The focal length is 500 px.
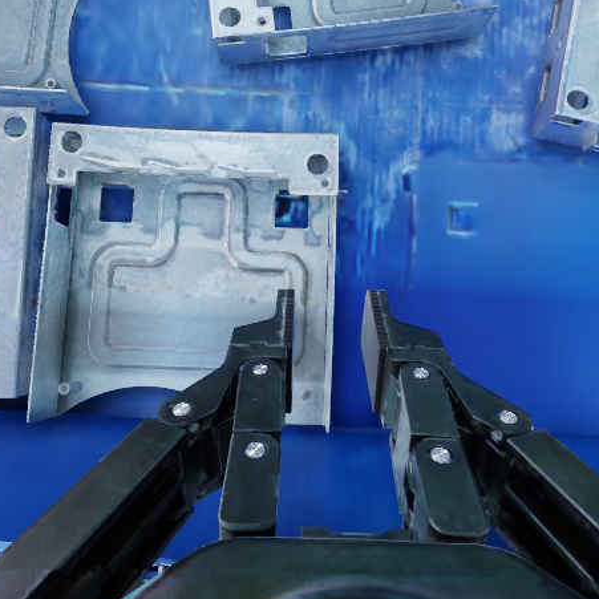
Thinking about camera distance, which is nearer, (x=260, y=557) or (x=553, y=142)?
(x=260, y=557)

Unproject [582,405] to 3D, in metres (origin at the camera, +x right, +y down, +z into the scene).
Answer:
(0.118, 0.044, 0.208)

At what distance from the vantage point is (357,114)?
21.7cm

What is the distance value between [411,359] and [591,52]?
0.16 metres

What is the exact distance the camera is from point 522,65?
21.8 centimetres

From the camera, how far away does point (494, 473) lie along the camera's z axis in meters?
0.10

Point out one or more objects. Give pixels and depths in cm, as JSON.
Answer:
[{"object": "silver metal accessory", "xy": [153, 320], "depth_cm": 20.6}]

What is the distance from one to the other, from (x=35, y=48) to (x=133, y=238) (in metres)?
0.10

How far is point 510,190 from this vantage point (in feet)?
0.70

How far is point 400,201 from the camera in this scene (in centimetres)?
21.4

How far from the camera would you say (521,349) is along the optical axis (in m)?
0.21

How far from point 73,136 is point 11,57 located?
54 mm

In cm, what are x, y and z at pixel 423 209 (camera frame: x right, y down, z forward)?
(5.3, -3.9, 21.4)

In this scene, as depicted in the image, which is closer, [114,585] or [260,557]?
[260,557]

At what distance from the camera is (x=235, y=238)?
0.21 meters

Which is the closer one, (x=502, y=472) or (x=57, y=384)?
(x=502, y=472)

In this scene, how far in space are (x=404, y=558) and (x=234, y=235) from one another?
0.16 metres

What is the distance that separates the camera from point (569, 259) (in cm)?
21.2
